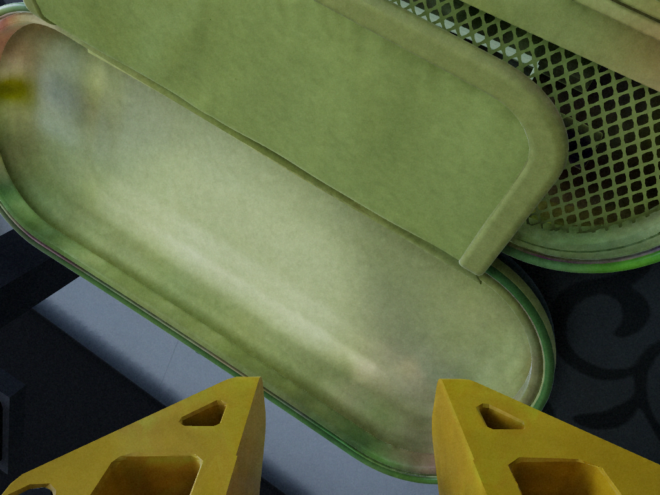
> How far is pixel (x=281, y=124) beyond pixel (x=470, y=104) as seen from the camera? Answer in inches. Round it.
Approximately 2 in
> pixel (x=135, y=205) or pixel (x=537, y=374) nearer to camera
Pixel (x=537, y=374)
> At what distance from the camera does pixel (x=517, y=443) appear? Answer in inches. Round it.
Approximately 3 in
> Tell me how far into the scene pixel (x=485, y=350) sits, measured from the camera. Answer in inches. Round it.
Approximately 9 in
